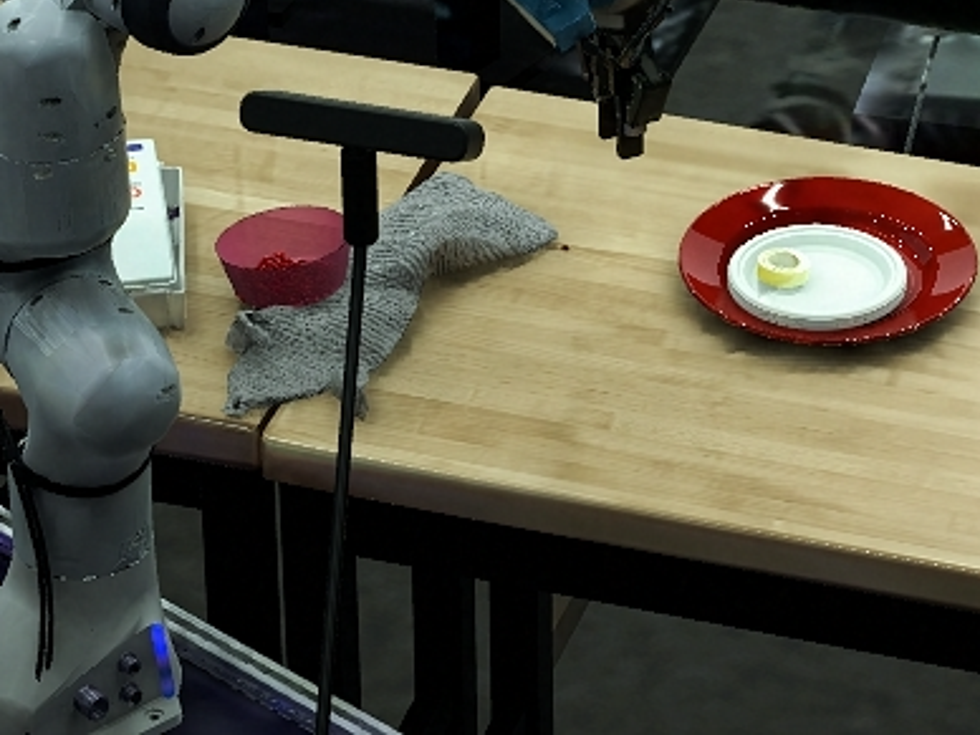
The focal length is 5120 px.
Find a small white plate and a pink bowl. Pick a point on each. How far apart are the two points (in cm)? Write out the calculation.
Small white plate: at (847, 258), depth ≈ 446.8 cm
Pink bowl: at (329, 261), depth ≈ 437.9 cm
Difference across the image ≈ 44.4 cm
Depth difference = 446.8 - 437.9 = 8.9 cm
Total distance = √(difference across the image² + depth difference²) = √(44.4² + 8.9²) = 45.3 cm
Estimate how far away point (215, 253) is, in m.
4.49
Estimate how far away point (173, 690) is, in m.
4.11
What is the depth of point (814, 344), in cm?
438.4
